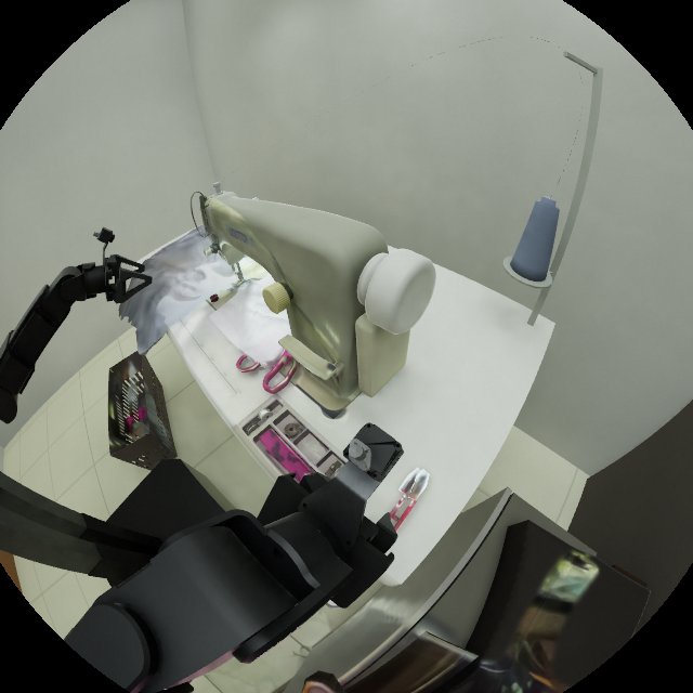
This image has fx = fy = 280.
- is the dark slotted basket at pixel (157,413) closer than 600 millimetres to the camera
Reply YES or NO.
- NO.
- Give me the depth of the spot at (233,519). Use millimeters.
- Somewhere near 132 millimetres.
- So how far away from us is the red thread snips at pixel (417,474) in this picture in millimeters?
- About 310 millimetres from the camera.
